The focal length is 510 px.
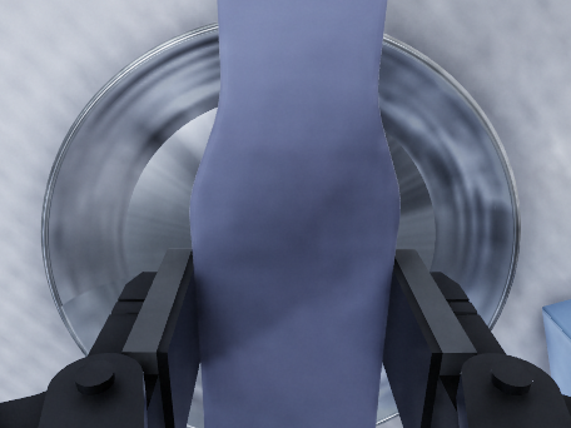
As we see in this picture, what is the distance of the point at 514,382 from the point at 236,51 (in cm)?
5.9

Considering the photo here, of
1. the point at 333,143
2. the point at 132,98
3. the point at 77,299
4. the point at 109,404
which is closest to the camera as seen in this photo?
the point at 109,404

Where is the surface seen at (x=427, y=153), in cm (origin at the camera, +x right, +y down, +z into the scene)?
(4.1, -1.7, 14.7)

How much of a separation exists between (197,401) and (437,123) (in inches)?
4.69

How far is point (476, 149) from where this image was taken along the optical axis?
14.0 cm

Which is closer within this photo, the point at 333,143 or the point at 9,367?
the point at 333,143

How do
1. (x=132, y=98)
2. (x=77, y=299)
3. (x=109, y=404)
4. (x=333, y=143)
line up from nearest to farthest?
(x=109, y=404), (x=333, y=143), (x=132, y=98), (x=77, y=299)

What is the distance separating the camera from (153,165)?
0.479 ft

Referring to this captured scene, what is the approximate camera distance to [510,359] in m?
0.071

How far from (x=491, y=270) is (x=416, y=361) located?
84mm

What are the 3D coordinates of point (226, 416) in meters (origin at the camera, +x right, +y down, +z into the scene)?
(-0.013, 0.043, 0.107)

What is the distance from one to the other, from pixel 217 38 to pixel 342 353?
0.080 metres

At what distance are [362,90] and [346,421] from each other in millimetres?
69

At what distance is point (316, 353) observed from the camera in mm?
102

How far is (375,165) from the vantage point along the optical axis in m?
0.086

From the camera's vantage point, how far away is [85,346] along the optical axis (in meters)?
0.156

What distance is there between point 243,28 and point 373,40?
1.9 centimetres

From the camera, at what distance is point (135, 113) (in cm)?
13.7

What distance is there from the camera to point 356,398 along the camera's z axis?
0.106 metres

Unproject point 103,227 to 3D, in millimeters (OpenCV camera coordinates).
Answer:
(-55, 4, 152)

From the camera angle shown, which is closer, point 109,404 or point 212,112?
point 109,404

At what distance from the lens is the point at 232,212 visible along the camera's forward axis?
90 mm

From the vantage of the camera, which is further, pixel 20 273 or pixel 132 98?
pixel 20 273
